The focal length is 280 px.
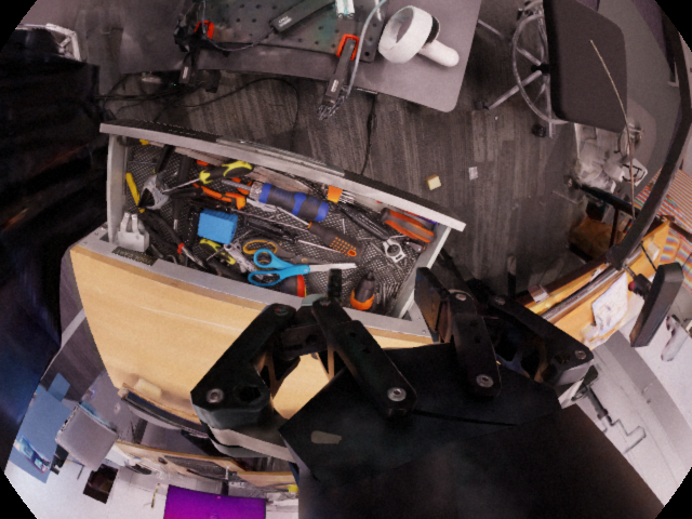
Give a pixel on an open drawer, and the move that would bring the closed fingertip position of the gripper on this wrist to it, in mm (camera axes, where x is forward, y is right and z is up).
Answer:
(181, 135), offset (161, -258, 194)

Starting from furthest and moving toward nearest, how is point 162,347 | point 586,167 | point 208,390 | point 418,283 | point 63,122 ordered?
point 586,167 > point 63,122 > point 162,347 > point 418,283 > point 208,390

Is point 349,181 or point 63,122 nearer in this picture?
point 349,181

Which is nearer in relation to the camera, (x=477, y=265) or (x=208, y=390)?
(x=208, y=390)

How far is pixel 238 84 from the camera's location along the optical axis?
93.6 cm

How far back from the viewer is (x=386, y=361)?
76 mm

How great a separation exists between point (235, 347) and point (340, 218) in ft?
1.34

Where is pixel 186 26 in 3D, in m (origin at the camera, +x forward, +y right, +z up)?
(0.237, -0.215, 0.315)

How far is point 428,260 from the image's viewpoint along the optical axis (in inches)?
19.42

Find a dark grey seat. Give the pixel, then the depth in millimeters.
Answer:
[570,58], 495 millimeters

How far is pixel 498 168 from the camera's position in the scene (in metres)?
1.21

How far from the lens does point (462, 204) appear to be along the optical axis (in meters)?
1.30

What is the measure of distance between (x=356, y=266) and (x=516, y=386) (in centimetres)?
46.2

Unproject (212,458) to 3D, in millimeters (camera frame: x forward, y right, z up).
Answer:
(1268, -825, -1233)

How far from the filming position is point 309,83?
38.18 inches

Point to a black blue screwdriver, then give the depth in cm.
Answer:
(305, 203), 42.4 cm

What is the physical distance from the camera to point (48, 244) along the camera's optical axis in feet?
1.51

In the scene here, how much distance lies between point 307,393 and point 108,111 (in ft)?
4.96

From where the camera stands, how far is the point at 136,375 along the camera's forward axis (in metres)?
0.50

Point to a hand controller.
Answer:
(416,39)

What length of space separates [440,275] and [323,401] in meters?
1.54
